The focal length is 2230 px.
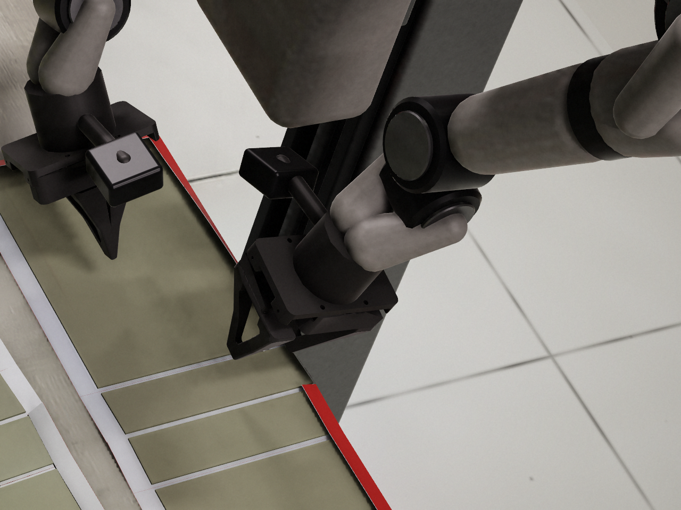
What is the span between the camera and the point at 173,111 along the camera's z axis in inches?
119.10

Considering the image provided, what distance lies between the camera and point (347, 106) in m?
1.718

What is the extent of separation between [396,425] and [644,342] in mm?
409

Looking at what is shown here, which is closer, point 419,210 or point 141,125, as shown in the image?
point 419,210

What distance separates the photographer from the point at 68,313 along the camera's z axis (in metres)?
1.662

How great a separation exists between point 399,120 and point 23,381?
349 mm

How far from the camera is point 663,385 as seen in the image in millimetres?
2923

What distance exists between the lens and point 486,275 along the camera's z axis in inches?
117.06

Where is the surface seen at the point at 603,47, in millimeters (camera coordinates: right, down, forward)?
(397, -315, 3371)

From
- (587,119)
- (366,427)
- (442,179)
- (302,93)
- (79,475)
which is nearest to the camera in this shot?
(587,119)

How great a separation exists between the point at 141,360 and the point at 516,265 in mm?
1406

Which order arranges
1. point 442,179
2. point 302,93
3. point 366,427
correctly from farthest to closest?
point 366,427
point 302,93
point 442,179

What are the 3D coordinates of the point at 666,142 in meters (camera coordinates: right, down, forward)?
(0.189, -0.066, 1.294)

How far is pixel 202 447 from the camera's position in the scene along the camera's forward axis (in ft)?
5.278

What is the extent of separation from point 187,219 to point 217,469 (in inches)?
9.59

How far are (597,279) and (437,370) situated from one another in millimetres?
317

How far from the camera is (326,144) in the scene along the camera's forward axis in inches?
74.17

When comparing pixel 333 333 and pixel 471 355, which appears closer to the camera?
pixel 333 333

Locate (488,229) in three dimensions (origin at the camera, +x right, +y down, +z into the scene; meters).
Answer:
(0.201, -0.034, 3.034)

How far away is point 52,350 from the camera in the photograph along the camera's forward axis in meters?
1.638

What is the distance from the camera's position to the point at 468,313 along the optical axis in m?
2.917

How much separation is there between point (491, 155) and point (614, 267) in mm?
1664

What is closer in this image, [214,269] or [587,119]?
[587,119]
